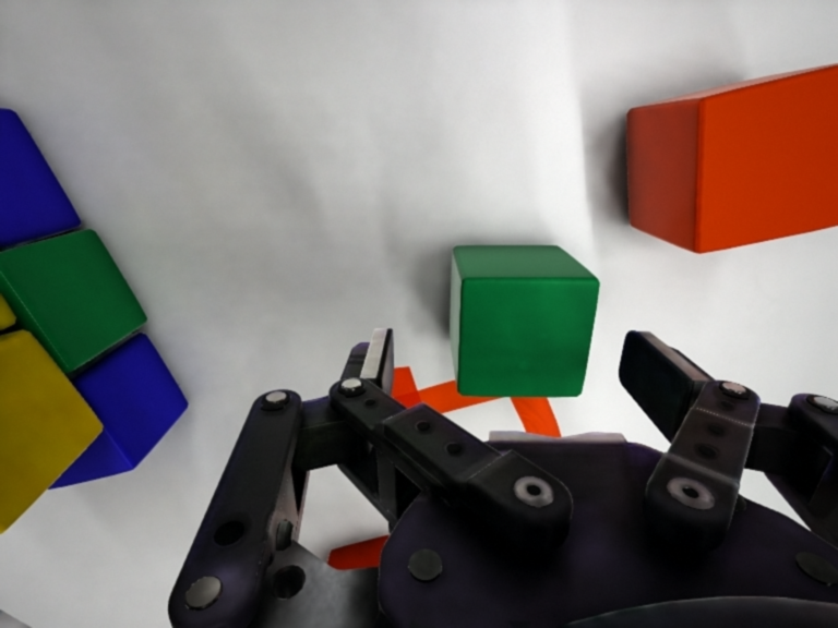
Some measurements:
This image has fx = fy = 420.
Q: How wide is the green cube at (x=495, y=306), for grasping purposes?
A: Approximately 5.7 centimeters.
Q: Estimate the true distance between the red cube at (x=680, y=154) and the green cube at (x=495, y=306).
A: Approximately 7.8 centimeters.
Q: Estimate how far from the lens the green cube at (x=495, y=306) is.
A: Approximately 15.1 centimeters.
